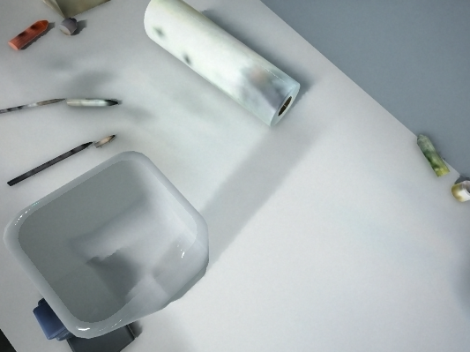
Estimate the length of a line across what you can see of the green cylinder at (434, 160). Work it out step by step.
Actual span: about 10.5 cm
Endpoints: (418, 135), (444, 174)
Apparent span = sqrt((444 - 418)^2 + (174 - 135)^2) = 47 px
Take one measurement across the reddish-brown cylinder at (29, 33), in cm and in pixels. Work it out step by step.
Actual span: about 8.4 cm
Endpoints: (12, 46), (47, 21)
Apparent span = sqrt((47 - 12)^2 + (46 - 21)^2) = 43 px
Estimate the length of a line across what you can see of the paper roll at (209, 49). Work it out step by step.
Actual span: about 32.0 cm
Endpoints: (148, 5), (289, 108)
Apparent span = sqrt((289 - 148)^2 + (108 - 5)^2) = 175 px
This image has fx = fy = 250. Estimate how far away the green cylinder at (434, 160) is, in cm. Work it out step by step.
Depth = focal length * actual span / apparent span = 250 * 10.5 / 47 = 55.9 cm
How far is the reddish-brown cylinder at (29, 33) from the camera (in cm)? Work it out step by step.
Depth = focal length * actual span / apparent span = 250 * 8.4 / 43 = 48.8 cm
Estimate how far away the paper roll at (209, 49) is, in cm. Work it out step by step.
Depth = focal length * actual span / apparent span = 250 * 32.0 / 175 = 45.7 cm
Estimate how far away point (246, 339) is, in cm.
36.6
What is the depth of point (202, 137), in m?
0.48
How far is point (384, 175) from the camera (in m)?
0.54
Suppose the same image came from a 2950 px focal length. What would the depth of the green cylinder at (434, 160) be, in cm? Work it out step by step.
Depth = focal length * actual span / apparent span = 2950 * 10.5 / 47 = 659.0 cm
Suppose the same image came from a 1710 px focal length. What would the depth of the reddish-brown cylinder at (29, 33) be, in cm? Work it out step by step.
Depth = focal length * actual span / apparent span = 1710 * 8.4 / 43 = 334.0 cm
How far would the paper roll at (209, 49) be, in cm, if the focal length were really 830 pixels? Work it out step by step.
Depth = focal length * actual span / apparent span = 830 * 32.0 / 175 = 151.8 cm
